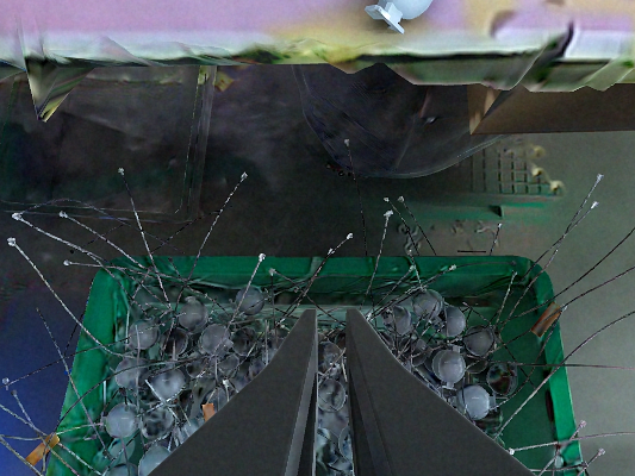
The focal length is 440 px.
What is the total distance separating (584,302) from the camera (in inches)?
31.46

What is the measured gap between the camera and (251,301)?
36.6 centimetres

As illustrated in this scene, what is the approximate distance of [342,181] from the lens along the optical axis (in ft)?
2.853

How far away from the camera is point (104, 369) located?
360 millimetres

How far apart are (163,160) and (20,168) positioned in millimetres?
251

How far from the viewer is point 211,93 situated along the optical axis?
2.946ft

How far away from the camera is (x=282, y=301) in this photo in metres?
0.384

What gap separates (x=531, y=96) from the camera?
0.360 m

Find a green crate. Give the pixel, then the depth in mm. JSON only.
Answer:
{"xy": [176, 375], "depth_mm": 334}

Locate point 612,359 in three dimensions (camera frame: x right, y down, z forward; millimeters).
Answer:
(532, 220, 779)

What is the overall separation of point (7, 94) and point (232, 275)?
895 mm

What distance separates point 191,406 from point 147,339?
0.064 m

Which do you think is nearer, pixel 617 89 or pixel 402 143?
pixel 617 89

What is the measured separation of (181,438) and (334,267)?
0.165m

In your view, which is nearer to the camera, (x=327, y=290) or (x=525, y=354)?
(x=525, y=354)

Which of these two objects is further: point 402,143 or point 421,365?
point 402,143

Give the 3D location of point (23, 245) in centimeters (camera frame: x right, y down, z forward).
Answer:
(-58.3, 1.5, 89.0)

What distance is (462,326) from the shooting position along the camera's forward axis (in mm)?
340
